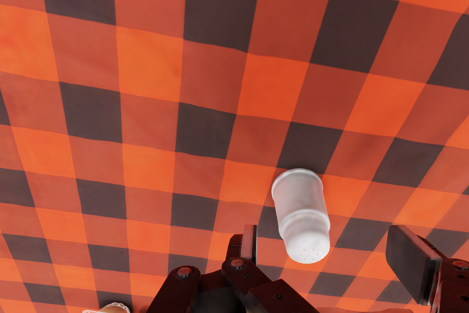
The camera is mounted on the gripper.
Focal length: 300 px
(1) lateral offset of the surface at (133, 137) from the gripper fingers?
Solution: 13.0 cm to the left
(2) lateral offset of the surface at (48, 150) from the gripper fingers?
Solution: 20.0 cm to the left
(3) Give me the in-plane correction for aiming the gripper at the light grey shaker at pixel (302, 189).
Solution: 0.2 cm to the left, then 0.7 cm up
(4) tcp to the light grey shaker at pixel (302, 189) along the approach axis, how far
Solution: around 6.1 cm
